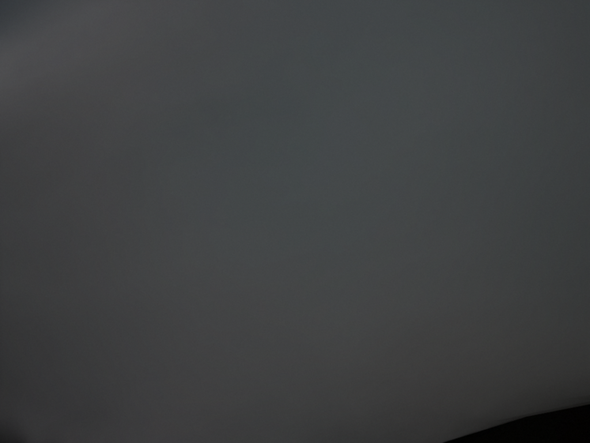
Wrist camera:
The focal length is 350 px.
Estimate how far from the lens the surface at (374, 203) is. Give it in m.
approximately 0.055 metres
Range to the surface at (397, 307)? Give it in m.
approximately 0.051 metres
camera to the surface at (582, 412) distance pls
Give it in m.
approximately 0.310 metres
From the camera, how far is the surface at (298, 367)? Give it in m.
approximately 0.050 metres
For the log: distance between the surface at (374, 203) and the surface at (298, 367)? Give it in m.
approximately 0.027 metres
Camera-to-surface at (431, 68) range? Give it in m.
approximately 0.060 metres
Please compute the straight-line distance between the surface at (397, 307) and the surface at (37, 53). Give it in m.
approximately 0.085 metres
